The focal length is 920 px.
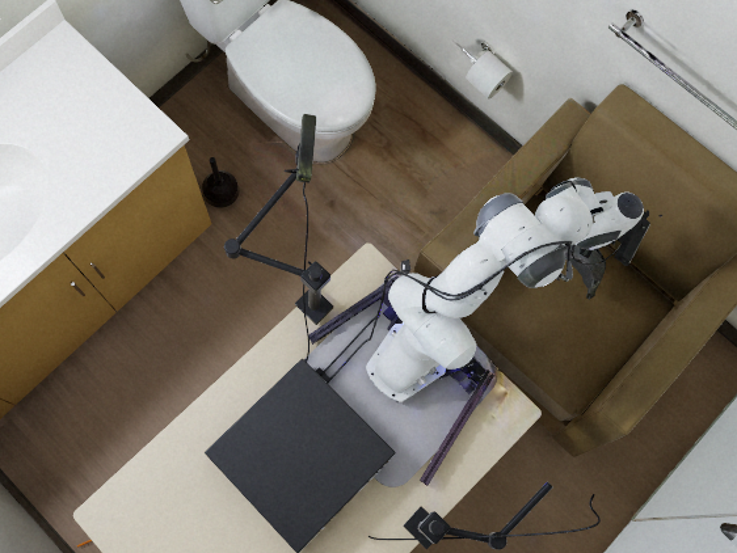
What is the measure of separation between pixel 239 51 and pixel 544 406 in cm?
156.3

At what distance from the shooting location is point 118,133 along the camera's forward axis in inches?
100.69

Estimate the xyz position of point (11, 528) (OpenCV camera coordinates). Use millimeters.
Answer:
(-1051, 742, 2685)

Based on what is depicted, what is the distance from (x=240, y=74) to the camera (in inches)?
122.11

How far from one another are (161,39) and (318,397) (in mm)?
1509

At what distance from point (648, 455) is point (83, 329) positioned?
1.992 m

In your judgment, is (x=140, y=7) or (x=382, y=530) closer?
(x=382, y=530)

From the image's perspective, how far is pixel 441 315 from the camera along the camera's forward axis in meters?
2.143

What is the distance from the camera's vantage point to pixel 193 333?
3290mm

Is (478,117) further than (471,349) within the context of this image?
Yes

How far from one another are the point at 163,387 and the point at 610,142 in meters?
1.715

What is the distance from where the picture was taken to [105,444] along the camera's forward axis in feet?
10.393

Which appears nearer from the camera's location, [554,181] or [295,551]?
[295,551]

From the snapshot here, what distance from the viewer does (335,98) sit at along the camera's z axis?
3092 millimetres

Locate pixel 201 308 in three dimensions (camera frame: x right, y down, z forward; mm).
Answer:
(-607, 117, 3316)

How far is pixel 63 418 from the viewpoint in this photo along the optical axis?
10.445 ft

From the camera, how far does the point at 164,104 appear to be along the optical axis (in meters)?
3.527
